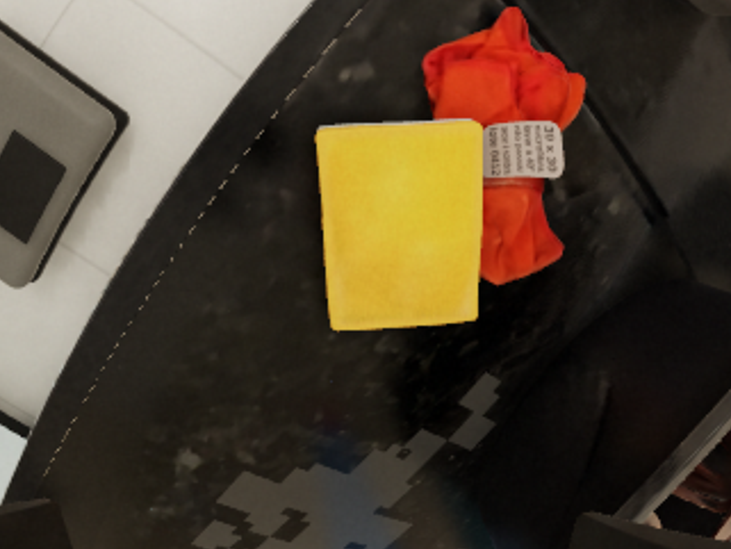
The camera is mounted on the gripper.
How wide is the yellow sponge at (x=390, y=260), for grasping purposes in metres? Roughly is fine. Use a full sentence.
To fit around the yellow sponge at (x=390, y=260), the fingers should spread 0.08 meters.
